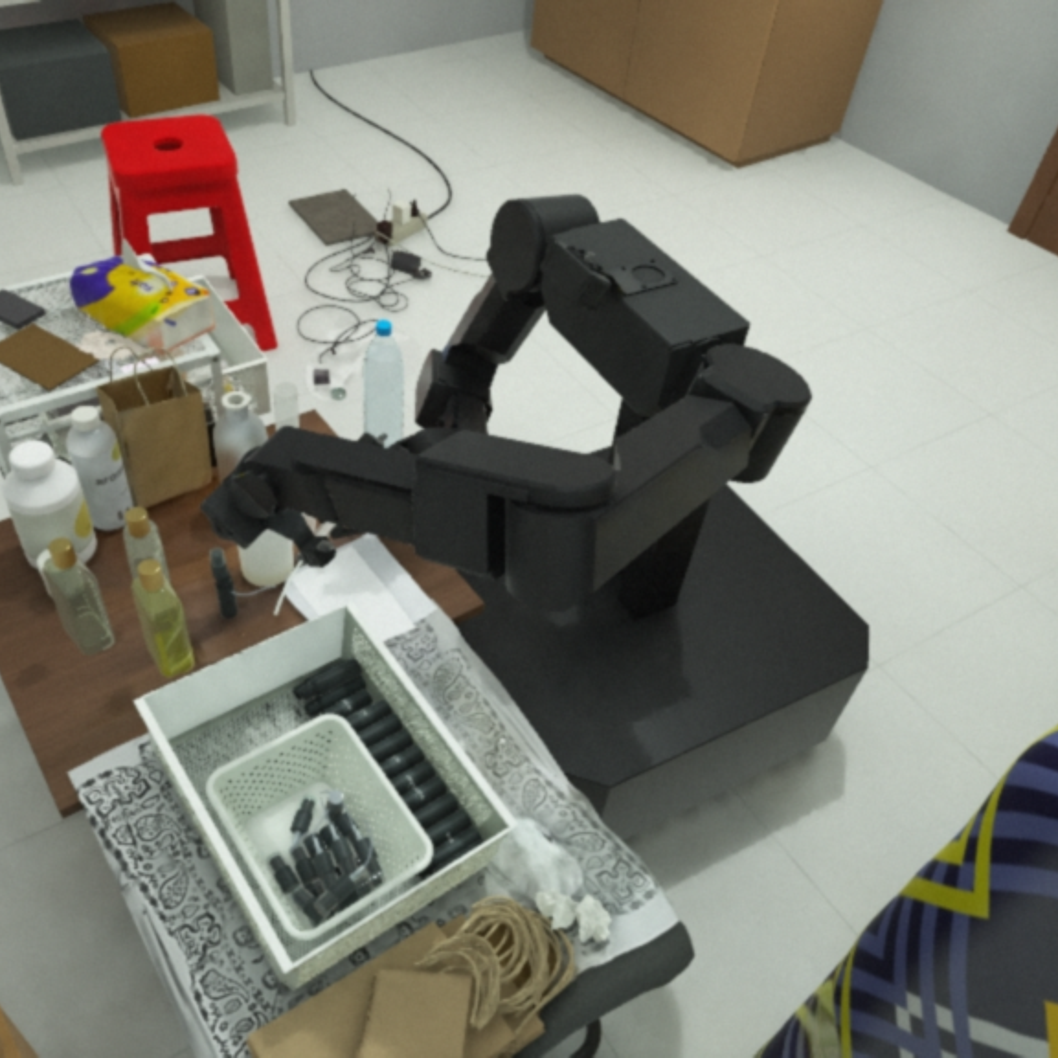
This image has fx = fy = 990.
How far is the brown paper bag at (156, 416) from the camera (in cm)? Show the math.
Actual size ≈ 22.6 cm
Edges: (133, 351), (184, 495)
Size in pixels = √((184 - 133)² + (495 - 351)²) = 153 px
Distance from the camera = focal length · actual size / size in pixels = 990 · 22.6 / 153 = 146.2 cm
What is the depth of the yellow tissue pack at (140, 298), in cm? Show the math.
Actual size ≈ 20.3 cm
Edges: (84, 265), (201, 335)
Size in pixels = √((201 - 84)² + (335 - 265)²) = 136 px
Distance from the camera = focal length · actual size / size in pixels = 990 · 20.3 / 136 = 147.8 cm
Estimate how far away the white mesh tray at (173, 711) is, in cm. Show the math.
Actual size ≈ 35.7 cm
Edges: (256, 644), (406, 918)
Size in pixels = √((406 - 256)² + (918 - 644)²) = 312 px
Distance from the camera = focal length · actual size / size in pixels = 990 · 35.7 / 312 = 113.3 cm
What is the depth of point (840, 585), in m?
1.990
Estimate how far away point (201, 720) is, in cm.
120.1
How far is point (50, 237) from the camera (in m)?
2.742
